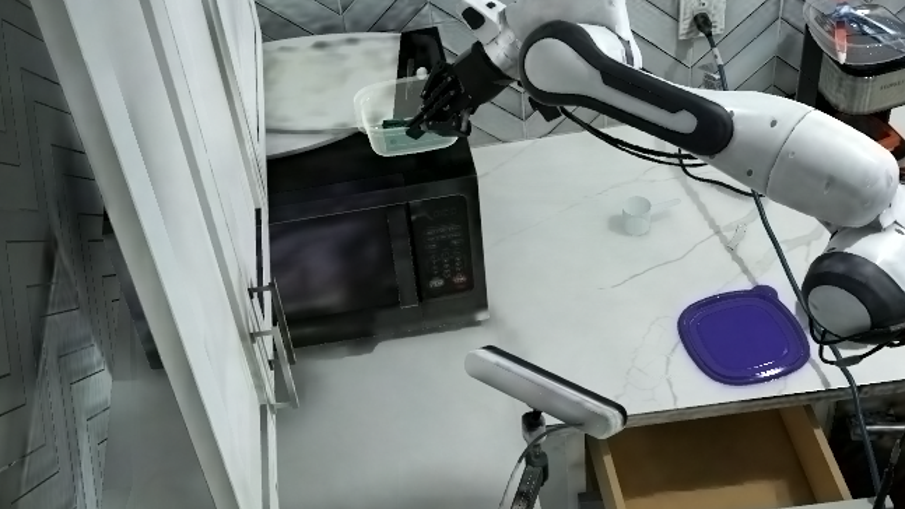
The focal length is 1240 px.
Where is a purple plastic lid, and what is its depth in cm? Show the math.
Location: (733, 332)
Opposite edges: (689, 355), (797, 319)
Apparent size = √((797 - 689)² + (355 - 319)²) = 114 px
Physical size ≈ 17.5 cm
Depth = focal length × physical size / apparent size = 1240 × 17.5 / 114 = 190.4 cm
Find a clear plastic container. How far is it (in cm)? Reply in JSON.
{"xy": [856, 51], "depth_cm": 187.5}
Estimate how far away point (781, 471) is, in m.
1.927
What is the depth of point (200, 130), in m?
1.222
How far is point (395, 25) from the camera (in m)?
2.125
